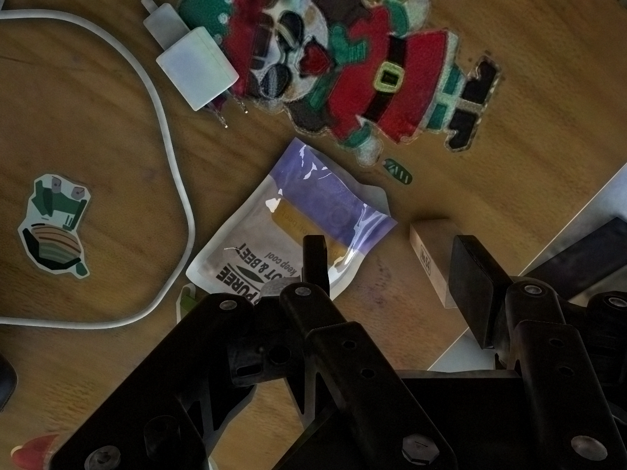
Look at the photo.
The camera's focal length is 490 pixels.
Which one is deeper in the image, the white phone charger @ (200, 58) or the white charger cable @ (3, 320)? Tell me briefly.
Farther: the white charger cable

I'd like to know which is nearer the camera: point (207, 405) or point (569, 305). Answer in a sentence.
It's point (207, 405).

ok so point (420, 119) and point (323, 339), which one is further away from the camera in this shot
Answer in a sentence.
Point (420, 119) is the farther one.

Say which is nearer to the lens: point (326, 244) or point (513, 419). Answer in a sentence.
Point (513, 419) sits closer.

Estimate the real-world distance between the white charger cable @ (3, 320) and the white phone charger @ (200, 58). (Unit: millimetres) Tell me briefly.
~178 mm

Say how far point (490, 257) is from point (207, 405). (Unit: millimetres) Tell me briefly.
Somewhere around 93 mm.

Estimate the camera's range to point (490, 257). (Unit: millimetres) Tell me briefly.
Looks like 149 mm.

